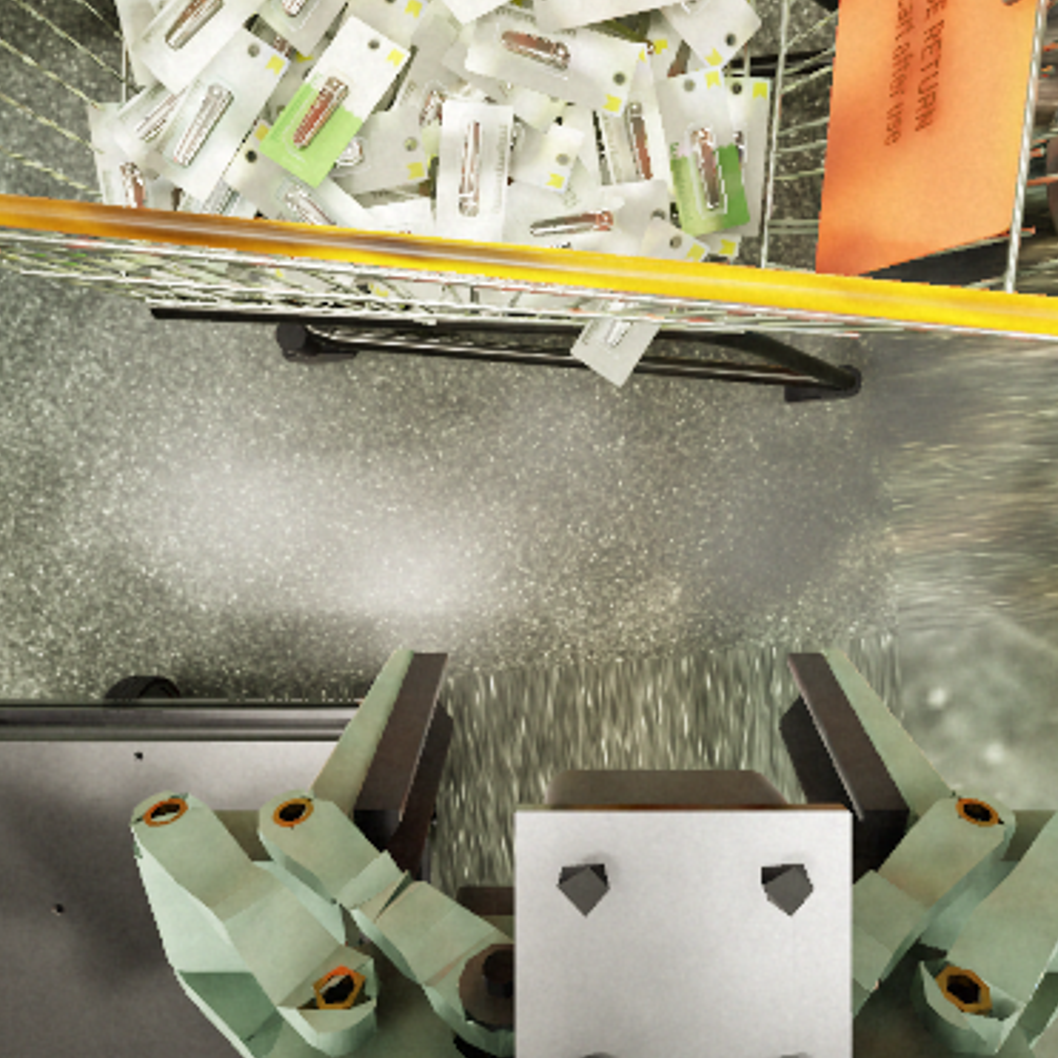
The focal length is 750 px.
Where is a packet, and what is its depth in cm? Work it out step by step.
Pixel: (223, 95)
Opposite edges: (173, 182), (260, 40)
Apparent size = √((260 - 173)² + (182 - 40)²) = 167 px
Actual size ≈ 12.1 cm
Depth = focal length × actual size / apparent size = 750 × 12.1 / 167 = 54.3 cm
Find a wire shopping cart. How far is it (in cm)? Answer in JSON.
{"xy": [965, 52], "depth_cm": 41.2}
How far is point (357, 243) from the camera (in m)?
0.25
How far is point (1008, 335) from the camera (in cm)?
28.9
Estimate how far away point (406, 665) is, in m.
0.16
